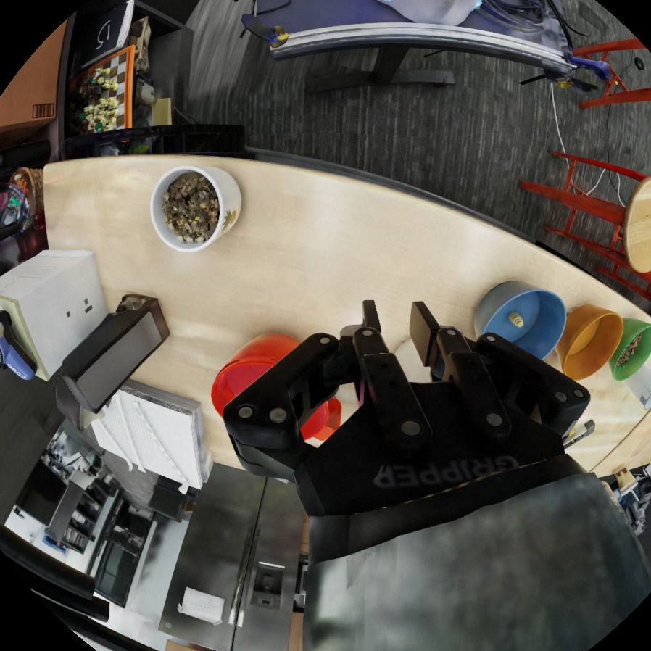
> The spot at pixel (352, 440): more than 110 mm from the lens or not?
No
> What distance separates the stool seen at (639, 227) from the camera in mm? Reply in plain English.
From where the picture was taken, the stool seen at (639, 227) is about 428 mm away.
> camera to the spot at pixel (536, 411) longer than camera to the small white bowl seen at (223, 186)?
No
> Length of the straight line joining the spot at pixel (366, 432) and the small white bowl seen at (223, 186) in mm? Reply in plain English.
As the crow flies, the spot at pixel (366, 432) to the small white bowl seen at (223, 186) is 230 mm.
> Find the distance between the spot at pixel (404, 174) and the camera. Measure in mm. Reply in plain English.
The range from the camera to the spot at pixel (404, 174) is 1056 mm.
